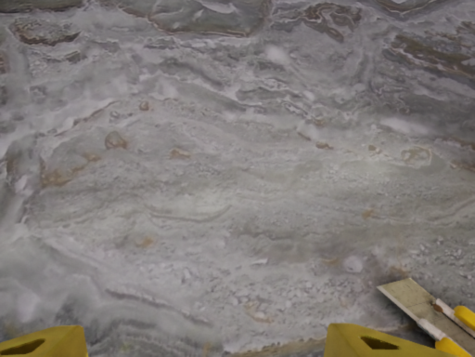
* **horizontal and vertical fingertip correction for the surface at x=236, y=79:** right by 0.5 in and up by 0.8 in
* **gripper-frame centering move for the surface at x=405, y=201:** right by 4.6 in and down by 1.7 in
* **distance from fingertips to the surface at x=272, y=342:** 4.9 in
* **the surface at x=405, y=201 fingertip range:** 7.8 in
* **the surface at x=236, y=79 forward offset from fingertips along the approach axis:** 9.1 in
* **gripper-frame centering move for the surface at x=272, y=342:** right by 1.1 in and down by 3.5 in
